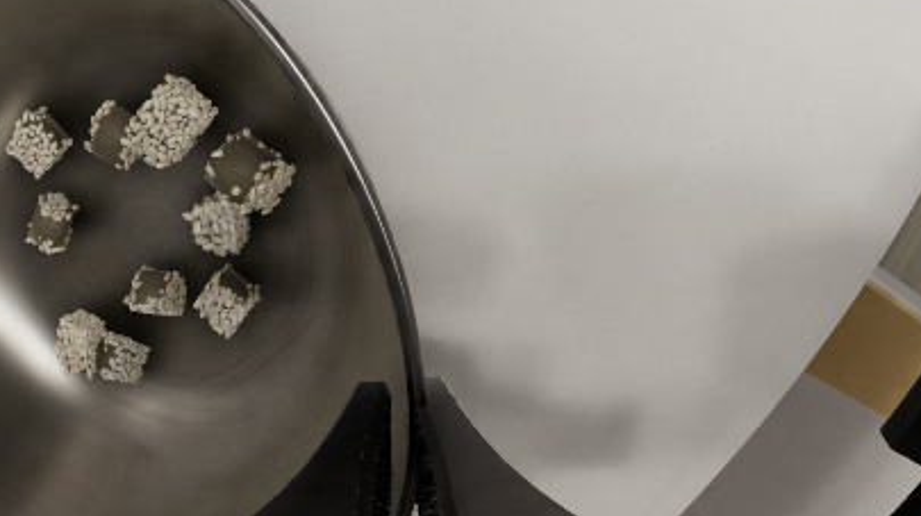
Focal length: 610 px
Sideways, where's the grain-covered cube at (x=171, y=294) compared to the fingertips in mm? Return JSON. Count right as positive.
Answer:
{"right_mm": -75}
